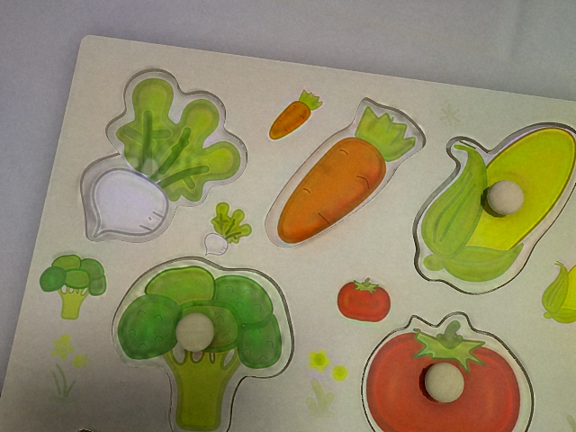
Estimate, in the real 3D scene, the distance from point 309,202 to point 529,332.
Answer: approx. 96 millimeters
For the log: distance between point 524,183 and point 1,322?
Answer: approx. 207 millimeters
How far is point 524,183 from me, looking through this camera?
Answer: approx. 228 millimeters
distance camera point 238,130
Answer: approx. 230 millimeters
i need the depth for point 529,332
Answer: approx. 215 millimeters
How far away does point 346,107 sit from the point where this was shot?
Answer: approx. 233 millimeters
Guess how far point 548,119 is from the lens.
Answer: approx. 234 millimeters
